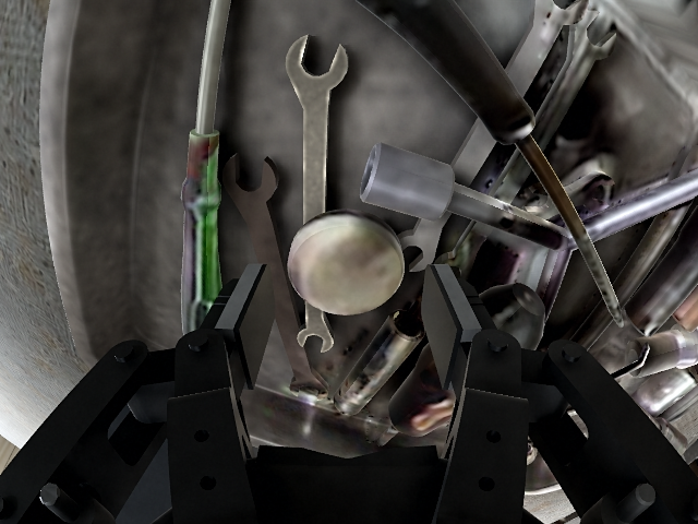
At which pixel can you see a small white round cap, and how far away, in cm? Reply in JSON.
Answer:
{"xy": [350, 255], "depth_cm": 11.5}

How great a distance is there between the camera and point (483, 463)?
0.146 feet

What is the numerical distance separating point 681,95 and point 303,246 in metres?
0.15

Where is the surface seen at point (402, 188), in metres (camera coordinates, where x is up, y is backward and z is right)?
(0.020, -0.093, 0.014)

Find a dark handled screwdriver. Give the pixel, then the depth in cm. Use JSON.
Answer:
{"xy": [452, 48], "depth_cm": 7.1}

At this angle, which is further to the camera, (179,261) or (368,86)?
(179,261)

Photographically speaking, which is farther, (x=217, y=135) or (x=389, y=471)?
(x=217, y=135)

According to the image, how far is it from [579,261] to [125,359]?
161 millimetres

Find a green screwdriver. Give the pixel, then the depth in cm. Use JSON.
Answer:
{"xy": [196, 206], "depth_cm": 11.2}

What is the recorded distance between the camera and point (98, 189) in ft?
0.36

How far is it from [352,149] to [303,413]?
161 millimetres

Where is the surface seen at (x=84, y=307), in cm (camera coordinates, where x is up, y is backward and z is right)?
(-2.2, -13.7, -12.7)

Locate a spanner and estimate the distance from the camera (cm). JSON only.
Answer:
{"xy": [549, 24], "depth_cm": 7.5}

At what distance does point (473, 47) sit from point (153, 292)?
0.565 feet

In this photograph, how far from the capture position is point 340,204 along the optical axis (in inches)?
4.90

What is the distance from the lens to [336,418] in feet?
0.68

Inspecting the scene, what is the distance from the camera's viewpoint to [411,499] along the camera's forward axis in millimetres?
45

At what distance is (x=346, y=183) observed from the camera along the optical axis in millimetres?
119

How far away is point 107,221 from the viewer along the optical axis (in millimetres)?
124

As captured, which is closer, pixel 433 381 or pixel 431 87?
pixel 431 87

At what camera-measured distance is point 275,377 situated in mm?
193
